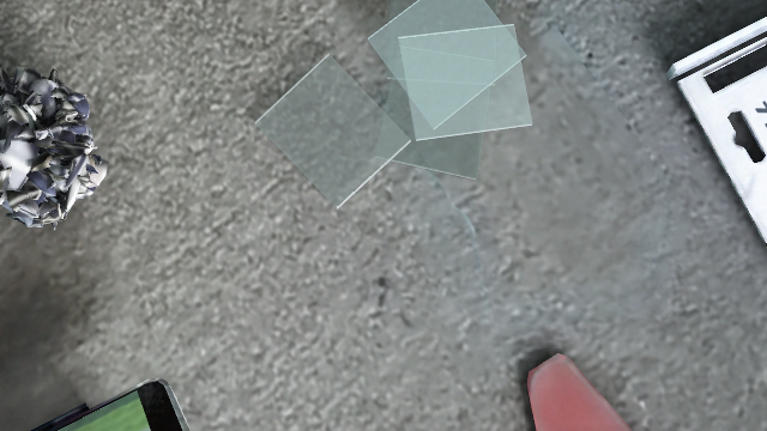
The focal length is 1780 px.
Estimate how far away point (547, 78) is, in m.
1.012
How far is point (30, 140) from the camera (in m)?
0.951
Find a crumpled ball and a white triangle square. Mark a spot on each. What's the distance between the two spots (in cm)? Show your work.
Crumpled ball: pixel (36, 144), depth ≈ 94.8 cm
White triangle square: pixel (713, 123), depth ≈ 99.8 cm
Difference in the image plane ≈ 36.9 cm
Depth difference = 99.8 - 94.8 = 5.0 cm
Distance = sqrt(difference in the image plane^2 + depth difference^2) = sqrt(36.9^2 + 5.0^2) = 37.2 cm
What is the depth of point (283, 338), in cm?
98.2
